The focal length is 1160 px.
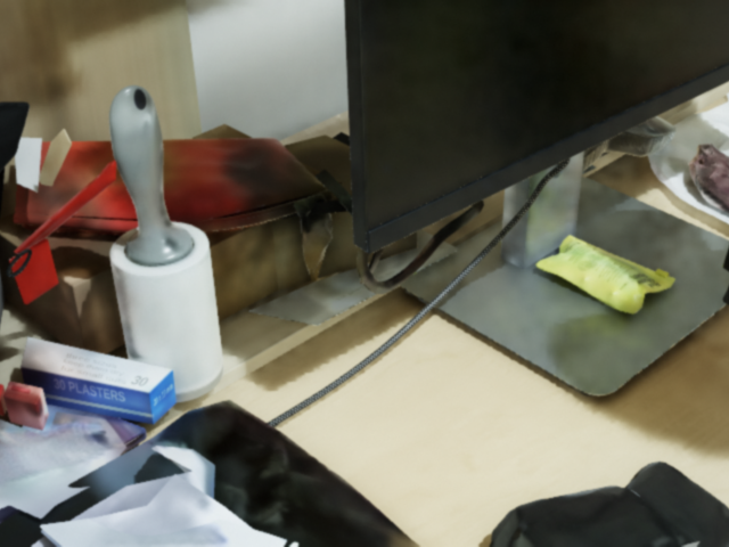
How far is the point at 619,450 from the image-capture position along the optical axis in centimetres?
79.8

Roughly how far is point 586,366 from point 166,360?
1.007ft

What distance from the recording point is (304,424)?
825 millimetres

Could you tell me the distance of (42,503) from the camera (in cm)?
70.9

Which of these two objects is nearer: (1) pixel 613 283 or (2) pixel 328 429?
(2) pixel 328 429

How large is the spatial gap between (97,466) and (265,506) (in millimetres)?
121

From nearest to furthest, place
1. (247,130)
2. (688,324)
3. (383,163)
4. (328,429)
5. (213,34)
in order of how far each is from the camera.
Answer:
(383,163) < (328,429) < (688,324) < (213,34) < (247,130)

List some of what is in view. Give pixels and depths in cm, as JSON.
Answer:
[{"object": "white lint roller", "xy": [178, 331], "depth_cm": 78.7}, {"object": "small pink block", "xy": [23, 397], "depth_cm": 78.6}, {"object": "flat grey strip", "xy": [332, 302], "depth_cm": 91.8}, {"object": "yellow packet", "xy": [606, 276], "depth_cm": 92.3}]

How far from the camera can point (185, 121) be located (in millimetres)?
1033

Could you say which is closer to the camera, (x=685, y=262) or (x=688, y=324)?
(x=688, y=324)

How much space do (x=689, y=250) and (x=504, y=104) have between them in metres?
0.324

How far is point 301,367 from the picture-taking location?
2.878 feet

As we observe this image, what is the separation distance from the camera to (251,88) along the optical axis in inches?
43.09

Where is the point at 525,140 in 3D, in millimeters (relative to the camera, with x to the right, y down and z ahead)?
(107, -88, 765)

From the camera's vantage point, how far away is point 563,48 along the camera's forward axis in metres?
0.750

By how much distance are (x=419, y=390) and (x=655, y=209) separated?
1.056 feet

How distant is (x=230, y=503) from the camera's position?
0.710 m

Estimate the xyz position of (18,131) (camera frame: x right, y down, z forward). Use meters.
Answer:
(-0.246, -0.101, 0.828)
